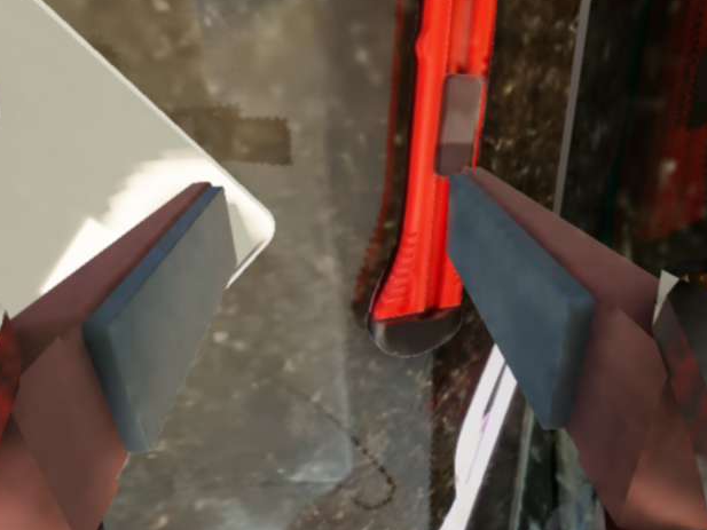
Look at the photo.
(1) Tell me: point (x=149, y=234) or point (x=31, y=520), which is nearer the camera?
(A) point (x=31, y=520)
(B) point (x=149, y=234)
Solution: A
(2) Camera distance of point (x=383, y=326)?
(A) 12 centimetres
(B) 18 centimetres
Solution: B
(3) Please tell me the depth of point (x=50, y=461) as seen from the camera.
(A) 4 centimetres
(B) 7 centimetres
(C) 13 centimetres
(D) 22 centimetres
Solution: A
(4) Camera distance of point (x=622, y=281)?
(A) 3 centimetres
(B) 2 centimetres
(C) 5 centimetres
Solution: C
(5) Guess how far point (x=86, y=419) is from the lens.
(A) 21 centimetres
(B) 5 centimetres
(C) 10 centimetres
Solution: B
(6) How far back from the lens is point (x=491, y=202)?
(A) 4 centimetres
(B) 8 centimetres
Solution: B
